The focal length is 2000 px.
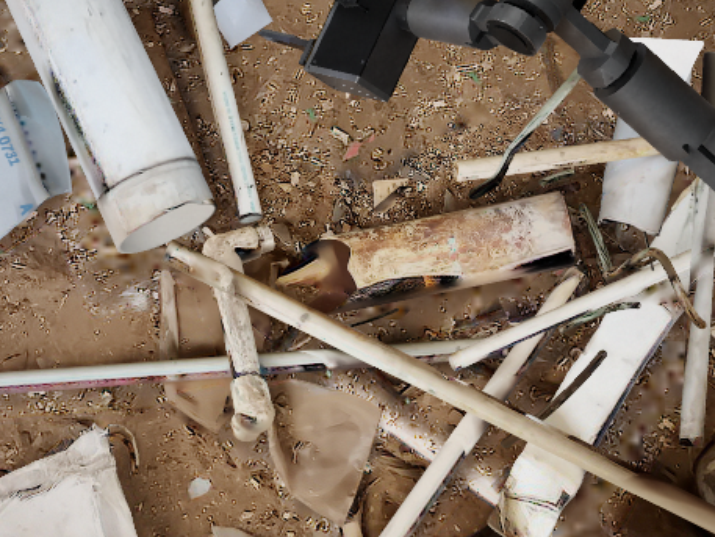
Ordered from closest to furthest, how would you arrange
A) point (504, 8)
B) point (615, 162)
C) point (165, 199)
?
point (504, 8) → point (165, 199) → point (615, 162)

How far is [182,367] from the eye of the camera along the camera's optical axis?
6.932 ft

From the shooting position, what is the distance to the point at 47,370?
2.107 metres

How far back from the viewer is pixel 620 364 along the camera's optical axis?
2158mm

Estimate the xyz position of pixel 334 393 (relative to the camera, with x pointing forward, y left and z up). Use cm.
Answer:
(214.3, 2.5, -13.4)

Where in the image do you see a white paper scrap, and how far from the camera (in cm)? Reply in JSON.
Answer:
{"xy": [237, 16], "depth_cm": 223.7}

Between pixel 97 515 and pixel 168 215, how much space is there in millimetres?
341

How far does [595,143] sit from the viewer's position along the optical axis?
2.174 metres

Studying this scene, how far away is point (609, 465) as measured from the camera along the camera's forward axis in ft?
6.876

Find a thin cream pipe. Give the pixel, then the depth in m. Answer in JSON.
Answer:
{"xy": [249, 188], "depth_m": 2.171}

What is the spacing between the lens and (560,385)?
214.9 cm

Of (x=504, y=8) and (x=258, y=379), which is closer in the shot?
(x=504, y=8)

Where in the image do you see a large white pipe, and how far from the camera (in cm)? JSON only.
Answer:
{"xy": [104, 105], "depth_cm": 209.2}

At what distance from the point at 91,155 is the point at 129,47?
0.407ft

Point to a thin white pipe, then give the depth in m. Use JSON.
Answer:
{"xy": [177, 370], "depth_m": 2.112}

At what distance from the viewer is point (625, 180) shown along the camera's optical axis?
219.5cm

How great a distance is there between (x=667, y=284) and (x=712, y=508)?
251 millimetres

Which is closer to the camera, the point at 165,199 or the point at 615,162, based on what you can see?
the point at 165,199

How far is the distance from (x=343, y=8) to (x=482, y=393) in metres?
0.504

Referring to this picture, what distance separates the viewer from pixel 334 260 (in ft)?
7.126

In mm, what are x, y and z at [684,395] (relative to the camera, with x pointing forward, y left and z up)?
(2140, -349, -135)
